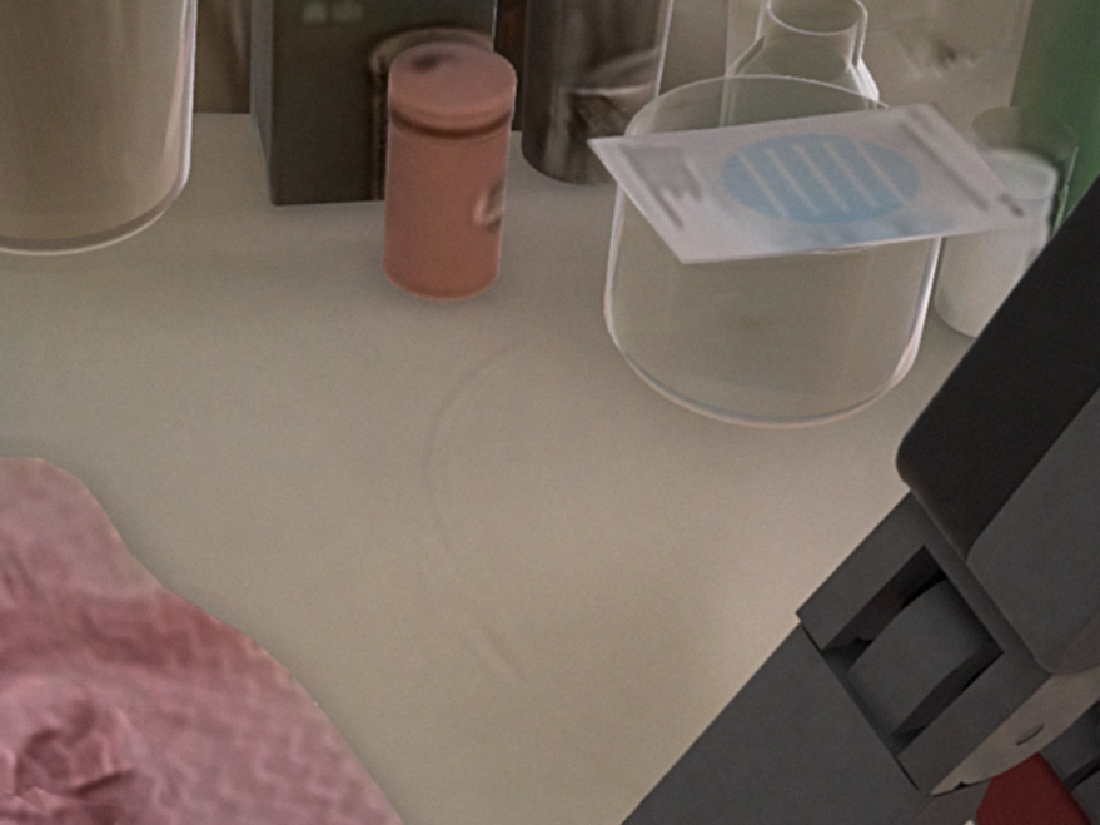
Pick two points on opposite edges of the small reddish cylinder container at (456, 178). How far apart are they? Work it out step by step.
Real size ≈ 4.2 cm
Opposite edges: (384, 206), (502, 214)
Size in pixels = √((502 − 384)² + (214 − 206)²) = 118 px
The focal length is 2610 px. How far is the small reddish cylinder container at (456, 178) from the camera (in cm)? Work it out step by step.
Depth = focal length × real size / size in pixels = 2610 × 4.2 / 118 = 92.9 cm
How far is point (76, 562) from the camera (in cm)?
80.4
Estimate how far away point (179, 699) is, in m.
0.76
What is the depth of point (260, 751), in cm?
74.9
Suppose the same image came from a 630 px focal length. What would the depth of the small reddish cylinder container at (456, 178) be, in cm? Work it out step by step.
Depth = focal length × real size / size in pixels = 630 × 4.2 / 118 = 22.4 cm
